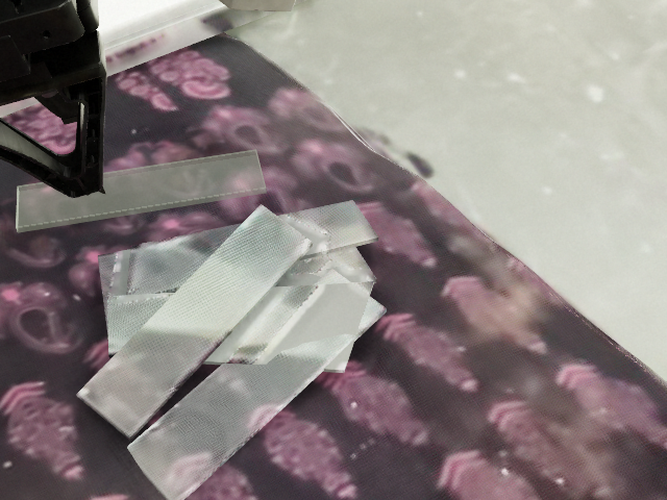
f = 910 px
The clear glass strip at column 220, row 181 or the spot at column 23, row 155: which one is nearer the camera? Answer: spot at column 23, row 155
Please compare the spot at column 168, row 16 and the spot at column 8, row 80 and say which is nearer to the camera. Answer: spot at column 8, row 80
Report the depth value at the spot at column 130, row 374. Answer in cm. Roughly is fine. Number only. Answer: 32
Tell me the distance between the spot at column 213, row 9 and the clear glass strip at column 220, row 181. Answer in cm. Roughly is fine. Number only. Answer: 14
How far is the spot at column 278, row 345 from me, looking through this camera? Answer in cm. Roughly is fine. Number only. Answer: 33
